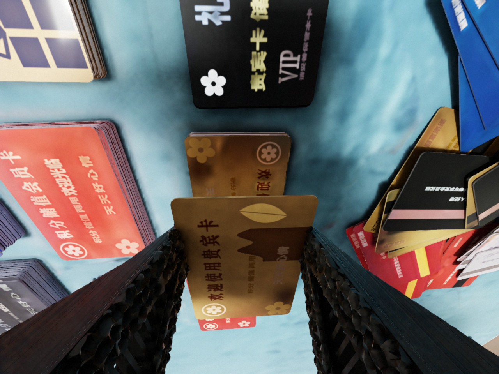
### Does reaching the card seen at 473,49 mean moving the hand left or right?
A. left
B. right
B. right

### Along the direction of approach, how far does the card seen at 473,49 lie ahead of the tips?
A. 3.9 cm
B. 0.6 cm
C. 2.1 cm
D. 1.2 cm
A. 3.9 cm

